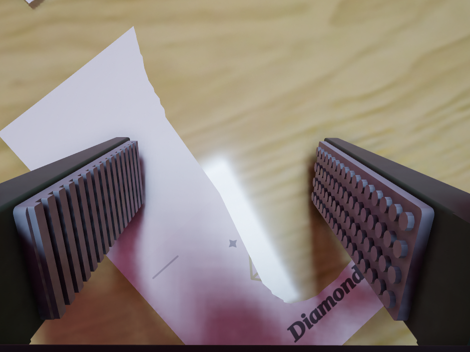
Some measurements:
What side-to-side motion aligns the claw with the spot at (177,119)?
Roughly 19 millimetres to the left.
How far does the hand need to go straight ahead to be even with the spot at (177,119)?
That'd be 14 millimetres.
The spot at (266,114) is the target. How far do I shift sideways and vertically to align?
I'd say 15 millimetres to the right and 18 millimetres up.
